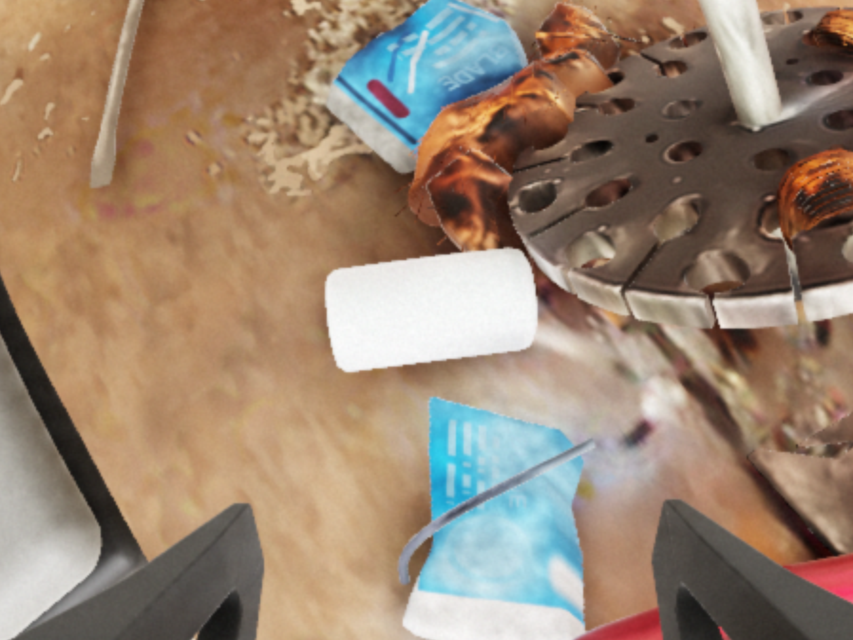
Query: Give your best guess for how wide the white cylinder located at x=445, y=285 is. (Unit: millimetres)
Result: Approximately 26 mm
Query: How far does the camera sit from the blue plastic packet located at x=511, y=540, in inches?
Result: Approximately 7.1 in
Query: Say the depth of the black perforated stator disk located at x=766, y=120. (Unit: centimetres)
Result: Approximately 15.9 cm
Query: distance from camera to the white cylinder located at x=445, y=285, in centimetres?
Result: Approximately 17.6 cm
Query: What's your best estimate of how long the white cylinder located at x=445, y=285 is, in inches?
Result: Approximately 2.0 in
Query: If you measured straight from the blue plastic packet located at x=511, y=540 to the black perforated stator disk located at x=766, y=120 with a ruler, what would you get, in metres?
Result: Approximately 0.124 m
